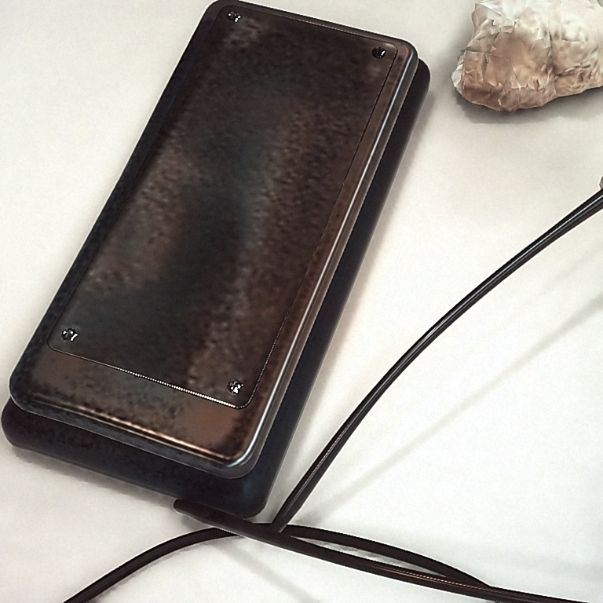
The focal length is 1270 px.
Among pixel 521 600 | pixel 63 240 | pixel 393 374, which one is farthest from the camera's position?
pixel 63 240

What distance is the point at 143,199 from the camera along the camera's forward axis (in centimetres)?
40.4

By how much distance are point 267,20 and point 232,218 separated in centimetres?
8.5

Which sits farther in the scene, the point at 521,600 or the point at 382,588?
the point at 382,588

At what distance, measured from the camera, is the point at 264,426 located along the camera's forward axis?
0.362 m

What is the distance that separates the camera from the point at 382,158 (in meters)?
0.422

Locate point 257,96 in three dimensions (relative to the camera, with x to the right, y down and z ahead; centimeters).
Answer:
(-1.5, -6.8, 42.5)

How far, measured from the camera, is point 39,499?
0.379 m

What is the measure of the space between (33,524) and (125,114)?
159 mm

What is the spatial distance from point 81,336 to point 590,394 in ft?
0.511

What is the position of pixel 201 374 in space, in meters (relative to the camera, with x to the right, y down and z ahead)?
(-0.029, 0.021, 0.370)

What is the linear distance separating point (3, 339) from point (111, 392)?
61 mm

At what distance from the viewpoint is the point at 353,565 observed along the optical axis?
0.327 m

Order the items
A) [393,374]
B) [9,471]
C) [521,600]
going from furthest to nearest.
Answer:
[9,471] > [393,374] > [521,600]

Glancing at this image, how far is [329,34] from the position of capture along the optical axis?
0.440 m

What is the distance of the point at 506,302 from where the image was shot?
41.0cm

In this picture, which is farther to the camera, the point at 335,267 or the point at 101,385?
the point at 335,267

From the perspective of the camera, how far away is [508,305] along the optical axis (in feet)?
1.342

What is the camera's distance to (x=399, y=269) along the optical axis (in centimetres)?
41.8

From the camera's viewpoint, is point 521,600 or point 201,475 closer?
point 521,600

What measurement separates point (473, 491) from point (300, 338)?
0.068 metres

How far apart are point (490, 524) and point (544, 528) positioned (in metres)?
0.016

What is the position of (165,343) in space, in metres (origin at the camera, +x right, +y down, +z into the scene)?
(-0.040, 0.012, 0.375)
